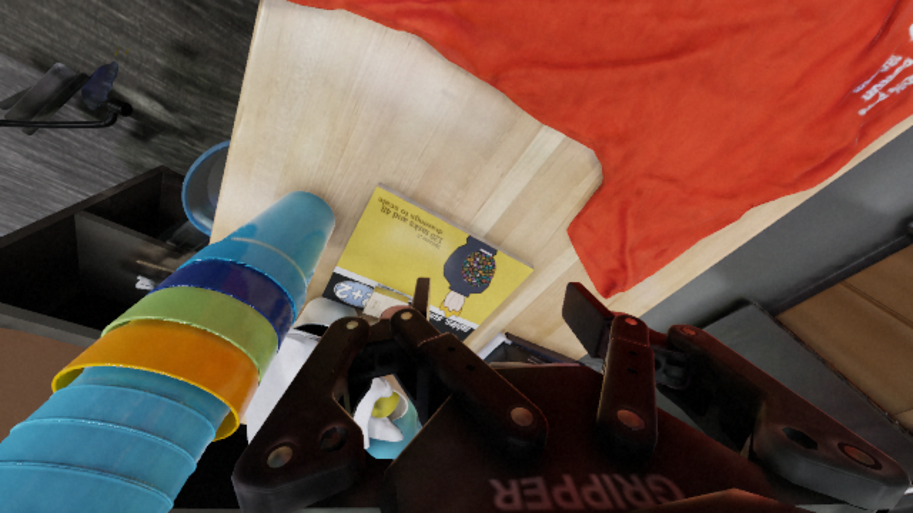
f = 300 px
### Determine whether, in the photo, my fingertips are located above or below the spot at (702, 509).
above

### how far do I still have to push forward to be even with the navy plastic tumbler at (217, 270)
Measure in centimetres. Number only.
4.2

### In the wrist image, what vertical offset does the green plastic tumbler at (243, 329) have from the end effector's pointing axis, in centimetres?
down by 3.2

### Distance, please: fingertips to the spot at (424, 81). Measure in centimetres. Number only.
21.9

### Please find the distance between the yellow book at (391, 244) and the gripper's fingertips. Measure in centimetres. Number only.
22.7

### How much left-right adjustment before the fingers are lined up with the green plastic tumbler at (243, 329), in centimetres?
left by 15.5

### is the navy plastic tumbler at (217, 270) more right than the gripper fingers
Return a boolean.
false

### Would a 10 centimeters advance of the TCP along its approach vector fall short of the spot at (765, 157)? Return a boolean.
true

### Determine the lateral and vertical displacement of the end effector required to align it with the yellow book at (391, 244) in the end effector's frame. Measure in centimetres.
left by 9.4 and down by 3.7

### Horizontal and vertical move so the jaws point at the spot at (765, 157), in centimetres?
right by 31.9 and up by 6.6

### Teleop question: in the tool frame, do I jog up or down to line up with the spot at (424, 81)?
up

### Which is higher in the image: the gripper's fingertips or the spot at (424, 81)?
the spot at (424, 81)

